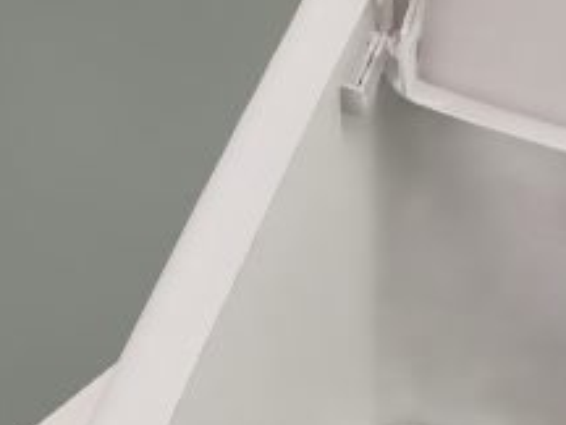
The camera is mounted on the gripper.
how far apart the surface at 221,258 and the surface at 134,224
137 cm
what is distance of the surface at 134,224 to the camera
160 cm
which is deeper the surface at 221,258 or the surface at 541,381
The surface at 541,381
